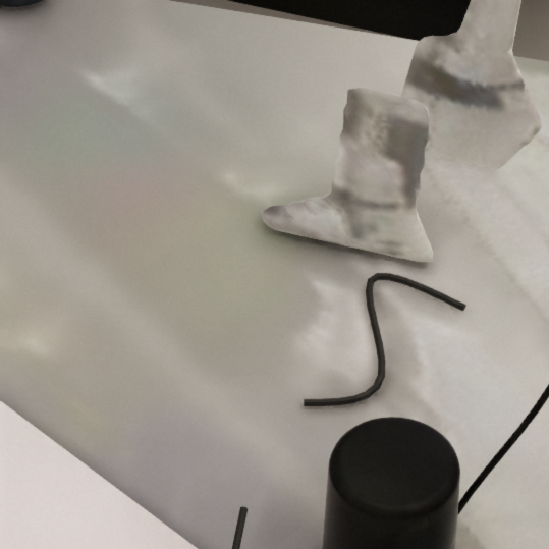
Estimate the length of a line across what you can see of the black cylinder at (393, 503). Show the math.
Real size ~ 7.8 cm
Opposite edges: (326, 499), (458, 507)
Size in the image = sqrt((458 - 326)**2 + (507 - 499)**2) = 132 px
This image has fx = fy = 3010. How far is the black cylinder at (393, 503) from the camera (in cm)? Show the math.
Distance from the camera = focal length * real size / size in the image = 3010 * 7.8 / 132 = 177.9 cm
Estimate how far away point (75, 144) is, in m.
2.088
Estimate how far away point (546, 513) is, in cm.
188.2
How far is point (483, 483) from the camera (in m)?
1.897
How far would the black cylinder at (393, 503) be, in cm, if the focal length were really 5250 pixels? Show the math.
Distance from the camera = focal length * real size / size in the image = 5250 * 7.8 / 132 = 310.2 cm
